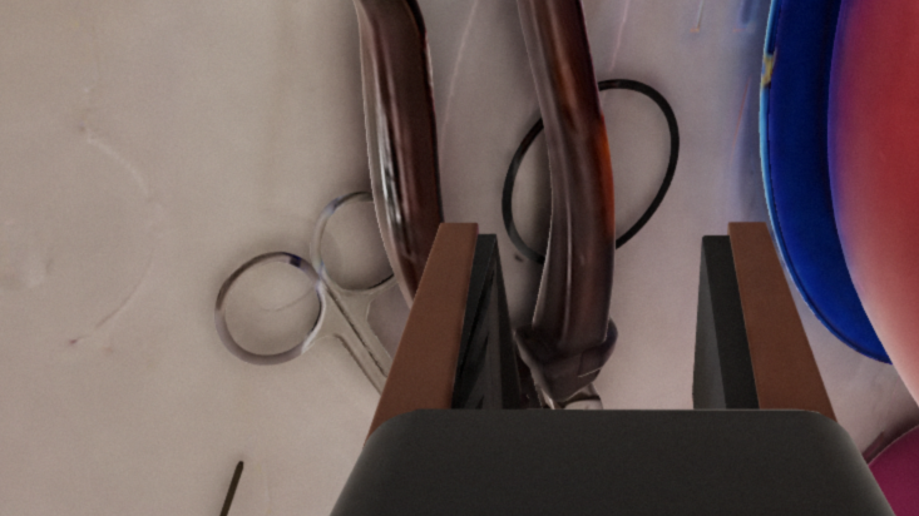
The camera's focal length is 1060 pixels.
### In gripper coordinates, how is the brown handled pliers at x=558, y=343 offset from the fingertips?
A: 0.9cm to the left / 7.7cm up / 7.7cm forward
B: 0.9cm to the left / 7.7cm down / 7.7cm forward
B

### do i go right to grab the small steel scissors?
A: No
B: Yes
A

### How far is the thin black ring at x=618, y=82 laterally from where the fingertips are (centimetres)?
0.4cm to the right

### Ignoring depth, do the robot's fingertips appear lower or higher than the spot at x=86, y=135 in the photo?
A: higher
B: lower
B

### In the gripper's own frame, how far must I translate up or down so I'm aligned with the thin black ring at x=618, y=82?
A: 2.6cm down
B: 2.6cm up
A

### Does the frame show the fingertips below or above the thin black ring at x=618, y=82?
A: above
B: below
B

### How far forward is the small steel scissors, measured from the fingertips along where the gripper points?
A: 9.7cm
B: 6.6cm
B

